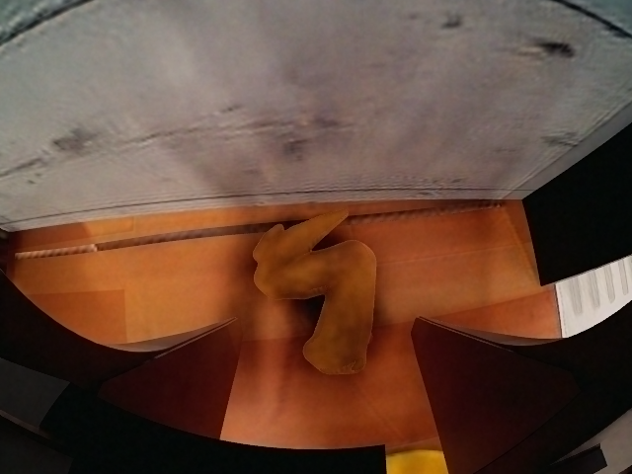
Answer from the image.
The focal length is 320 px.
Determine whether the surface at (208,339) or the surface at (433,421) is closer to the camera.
the surface at (208,339)
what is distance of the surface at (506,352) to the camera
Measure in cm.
about 6.2 cm
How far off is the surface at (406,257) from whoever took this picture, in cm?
about 15.0 cm
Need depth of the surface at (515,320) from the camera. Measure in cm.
about 14.2 cm
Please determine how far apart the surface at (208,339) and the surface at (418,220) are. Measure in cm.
about 11.2 cm
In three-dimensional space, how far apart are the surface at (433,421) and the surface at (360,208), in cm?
about 11.1 cm
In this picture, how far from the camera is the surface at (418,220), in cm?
about 15.5 cm
